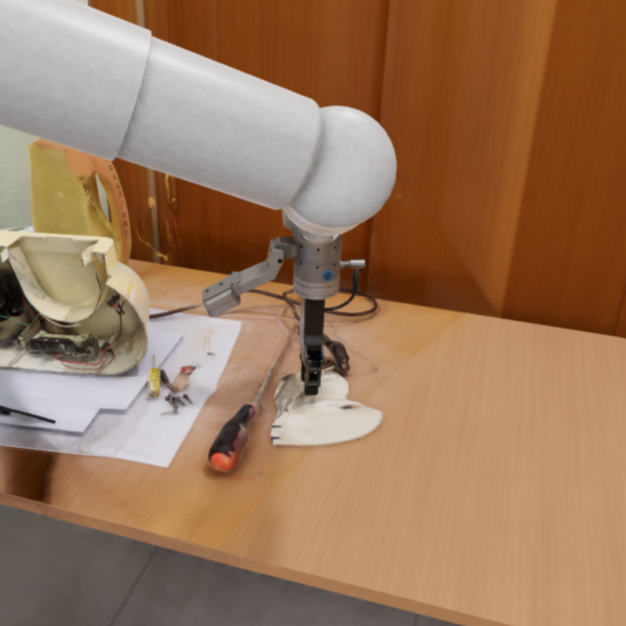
Prompt: Is the dark brown power cord at x=337, y=354 more than 17 in from where the picture was taken?
Response: Yes

Prompt: Is the cream appliance housing at x=44, y=297 more than 54 in from where the picture was taken?
Response: No

Prompt: Is the long screwdriver at x=226, y=444 more than 80 in from where the picture was taken?
Response: No

Prompt: Is the surface at x=417, y=247 more than 100 in from where the picture was taken?
Response: No

Prompt: Is the surface at x=182, y=317 more than 20 in from where the picture was taken?
Response: Yes

Prompt: Is the surface at x=193, y=359 more than 28 in from where the picture was taken?
Response: Yes

Prompt: What's the length of the vector from the long screwdriver at x=226, y=444 to the cream appliance housing at x=44, y=297?
Response: ~15.1 in

